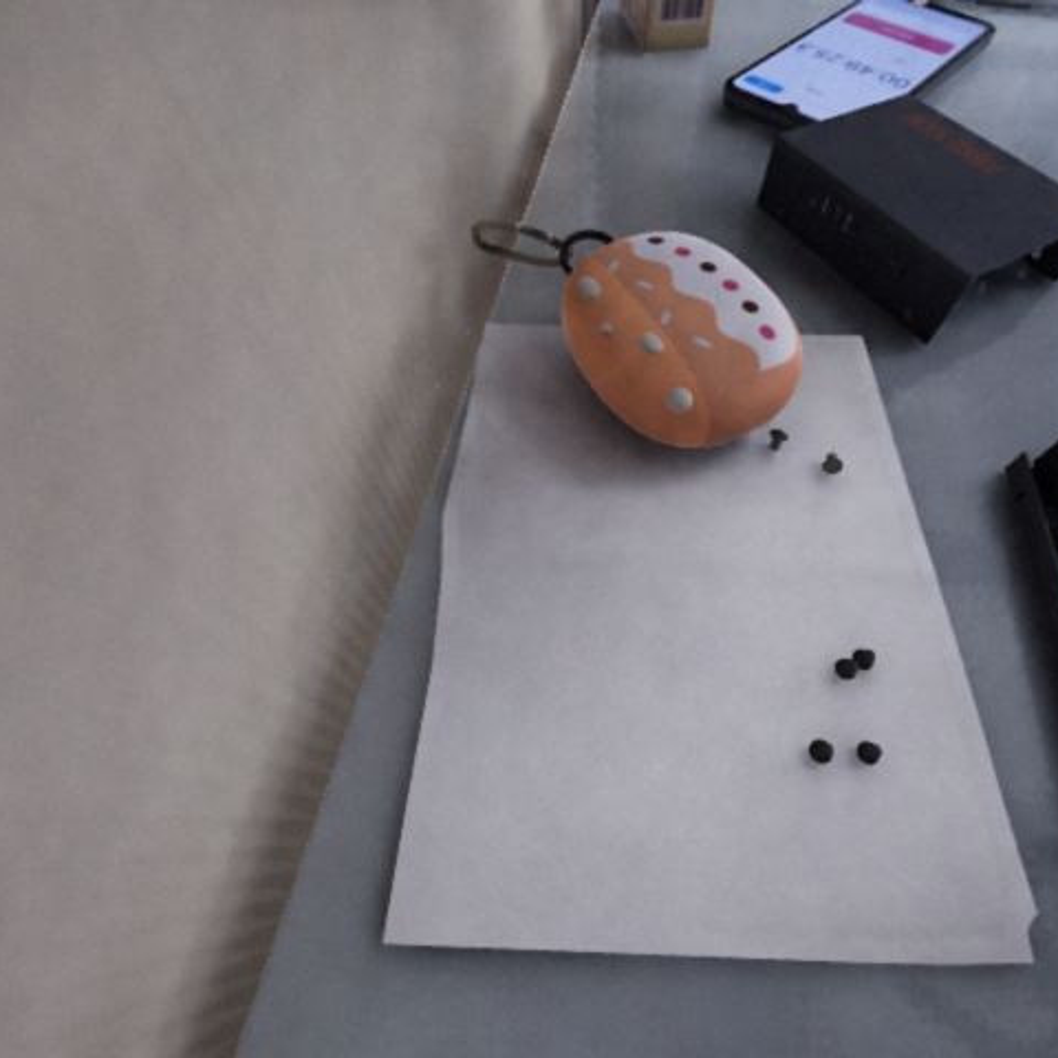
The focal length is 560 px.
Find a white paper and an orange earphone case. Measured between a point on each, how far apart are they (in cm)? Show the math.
White paper: pixel (728, 565), depth ~ 14.8 cm
Orange earphone case: pixel (662, 360), depth ~ 14.4 cm
Gap across the image ~ 5.6 cm
Depth gap = 14.8 - 14.4 = 0.4 cm
Distance = sqrt(gap across the image**2 + depth gap**2) = sqrt(5.6**2 + 0.4**2) = 5.6 cm
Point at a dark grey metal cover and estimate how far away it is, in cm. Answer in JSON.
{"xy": [902, 186], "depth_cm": 19.5}
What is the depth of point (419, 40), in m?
0.155
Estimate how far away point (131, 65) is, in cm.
7.5
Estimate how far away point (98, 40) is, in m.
0.071
